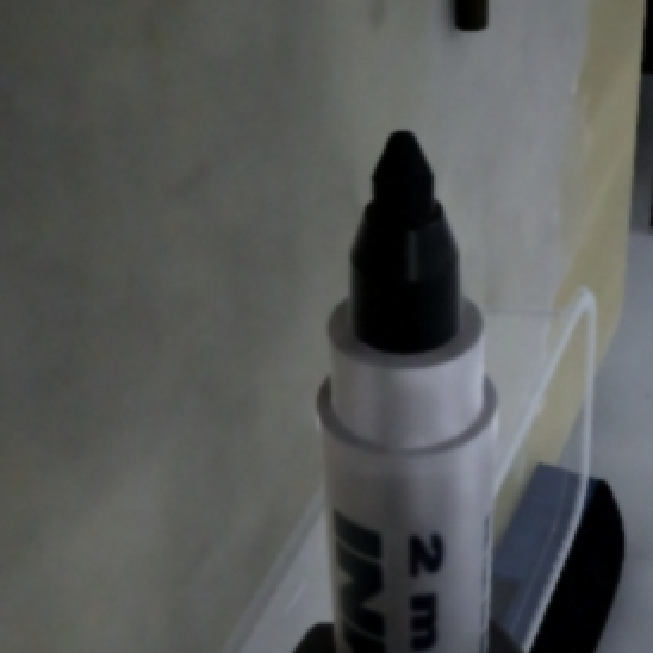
the spot at pixel (153, 399)-the spot at pixel (542, 284) closer to camera - The spot at pixel (153, 399)
the spot at pixel (58, 158) depth value - 17.6 centimeters
the spot at pixel (84, 415) camera depth - 19.7 centimeters
nearer the camera, the spot at pixel (120, 420) or the spot at pixel (234, 439) - The spot at pixel (120, 420)
the spot at pixel (187, 494) z-depth - 23.6 centimeters
the spot at pixel (234, 439) to the spot at pixel (153, 399) straight line - 3.8 centimeters
